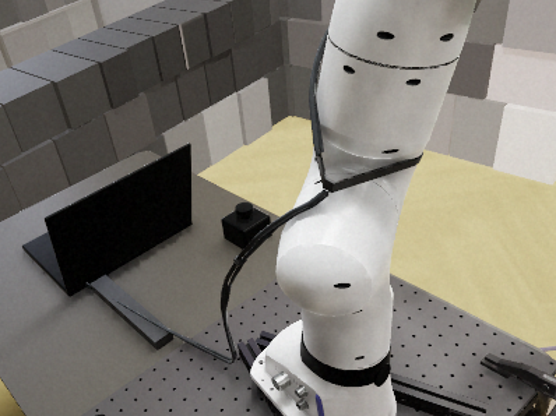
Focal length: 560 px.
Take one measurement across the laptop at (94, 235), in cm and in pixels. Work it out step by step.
Physical span: about 40.1 cm
Endpoints: (40, 267), (191, 178)
Span in pixels = sqrt((191 - 40)^2 + (267 - 178)^2) = 175 px
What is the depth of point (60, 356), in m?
1.065
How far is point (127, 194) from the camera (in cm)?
111.6
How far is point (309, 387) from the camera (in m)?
0.743
